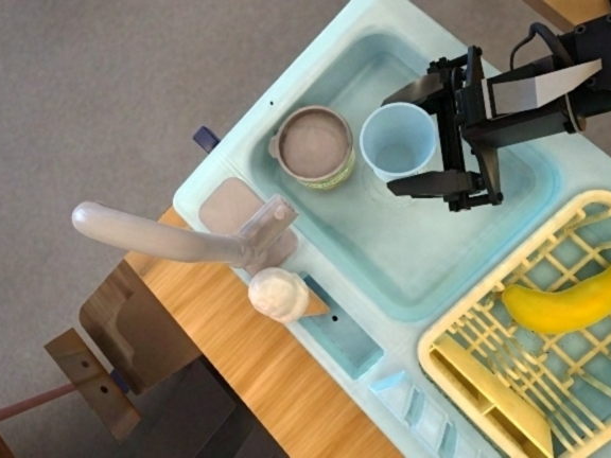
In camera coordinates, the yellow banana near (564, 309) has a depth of 34 cm.
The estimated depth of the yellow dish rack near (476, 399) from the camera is 37 cm.
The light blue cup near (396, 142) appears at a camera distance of 34 cm.
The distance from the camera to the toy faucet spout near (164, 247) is 23 cm.
